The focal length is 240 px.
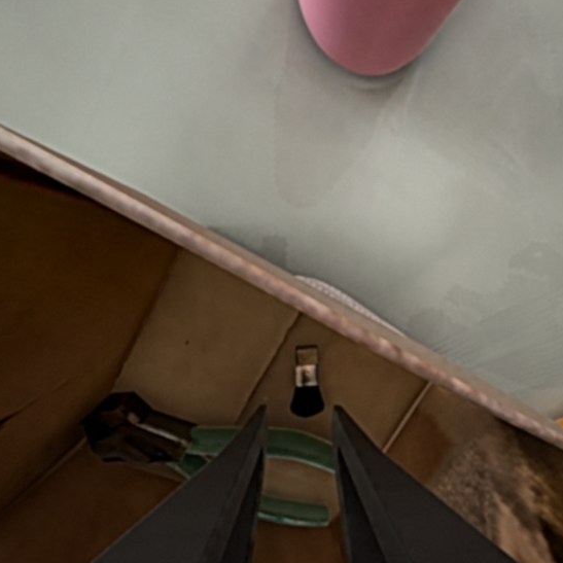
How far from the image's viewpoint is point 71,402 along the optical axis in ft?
0.326

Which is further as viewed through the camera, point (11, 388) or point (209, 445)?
point (209, 445)

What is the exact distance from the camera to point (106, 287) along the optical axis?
83 millimetres

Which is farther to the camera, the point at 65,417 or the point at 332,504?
the point at 332,504

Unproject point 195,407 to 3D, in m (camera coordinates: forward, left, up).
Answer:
(0.122, 0.041, -0.069)

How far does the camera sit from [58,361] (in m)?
0.080

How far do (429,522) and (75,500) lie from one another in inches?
5.72

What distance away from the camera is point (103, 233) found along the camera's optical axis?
72 millimetres

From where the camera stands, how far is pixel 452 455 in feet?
0.298

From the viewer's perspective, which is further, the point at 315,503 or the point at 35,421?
the point at 315,503

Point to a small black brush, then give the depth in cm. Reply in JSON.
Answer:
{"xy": [308, 382], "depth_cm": 12.2}

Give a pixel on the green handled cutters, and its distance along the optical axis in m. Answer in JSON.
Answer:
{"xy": [139, 423], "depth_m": 0.110}

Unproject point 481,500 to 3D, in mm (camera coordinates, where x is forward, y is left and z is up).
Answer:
(72, -77, -86)

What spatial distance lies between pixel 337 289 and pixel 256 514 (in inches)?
3.92

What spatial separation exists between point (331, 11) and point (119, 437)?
193mm

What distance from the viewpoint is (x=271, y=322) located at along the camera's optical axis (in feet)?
0.392

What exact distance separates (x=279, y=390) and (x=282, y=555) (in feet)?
0.281

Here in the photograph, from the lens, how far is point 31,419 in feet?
0.270

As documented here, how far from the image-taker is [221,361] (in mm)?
121
